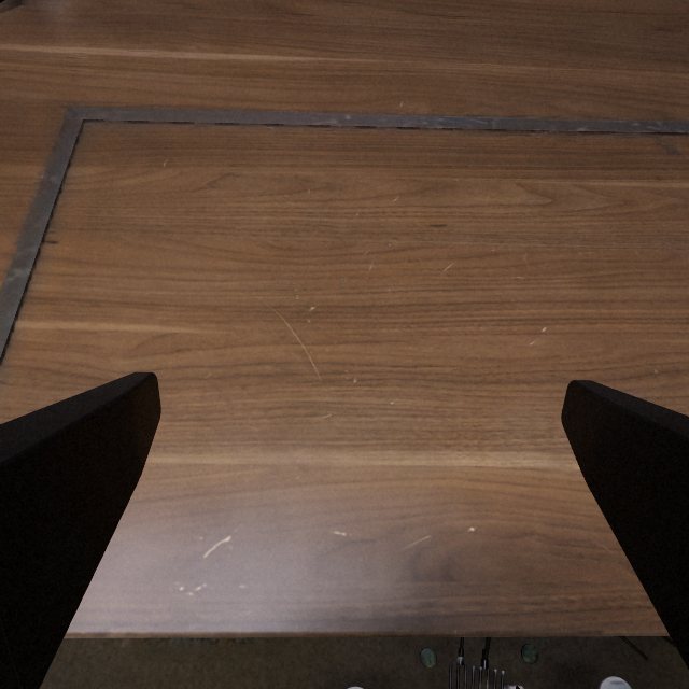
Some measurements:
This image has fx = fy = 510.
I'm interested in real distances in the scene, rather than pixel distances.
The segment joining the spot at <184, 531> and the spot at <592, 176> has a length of 49.3 cm.
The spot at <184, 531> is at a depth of 34.8 cm.
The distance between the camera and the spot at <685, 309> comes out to 44.7 cm.
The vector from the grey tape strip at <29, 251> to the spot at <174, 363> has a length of 17.1 cm.
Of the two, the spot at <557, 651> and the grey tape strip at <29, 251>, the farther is the spot at <557, 651>.
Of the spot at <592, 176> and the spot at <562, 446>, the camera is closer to the spot at <562, 446>.
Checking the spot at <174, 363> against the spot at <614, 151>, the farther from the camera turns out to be the spot at <614, 151>.
